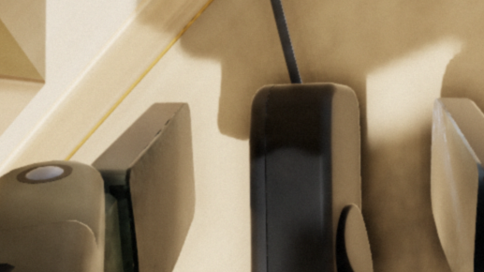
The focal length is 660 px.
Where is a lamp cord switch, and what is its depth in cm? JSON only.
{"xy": [296, 231], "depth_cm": 11.1}
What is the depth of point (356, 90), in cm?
13.0
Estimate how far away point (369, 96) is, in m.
0.13
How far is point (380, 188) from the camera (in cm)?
12.8
